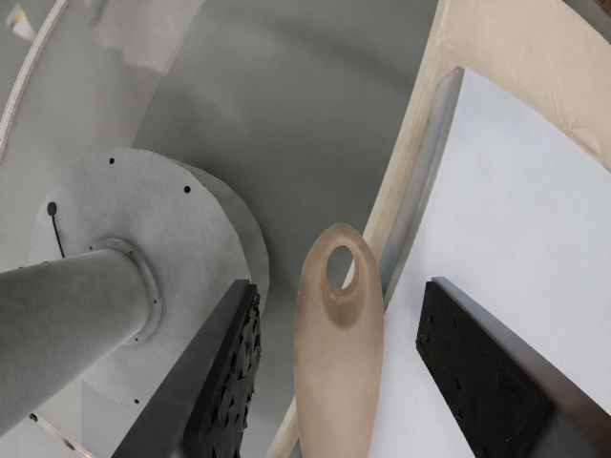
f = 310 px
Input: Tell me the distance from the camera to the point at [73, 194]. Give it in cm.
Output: Its depth is about 44.9 cm.
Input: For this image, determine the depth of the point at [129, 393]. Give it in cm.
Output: The camera is 47.5 cm from the point at [129, 393].
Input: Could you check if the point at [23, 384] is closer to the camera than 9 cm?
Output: No.
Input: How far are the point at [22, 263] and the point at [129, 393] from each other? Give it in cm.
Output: About 72.6 cm.
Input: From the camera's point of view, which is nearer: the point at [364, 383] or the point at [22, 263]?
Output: The point at [364, 383], I think.
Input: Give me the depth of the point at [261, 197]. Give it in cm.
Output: Approximately 72.0 cm.
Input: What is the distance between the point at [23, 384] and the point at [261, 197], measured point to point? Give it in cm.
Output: Around 61.3 cm, point to point.
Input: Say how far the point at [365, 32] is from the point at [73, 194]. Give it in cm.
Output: roughly 78.4 cm
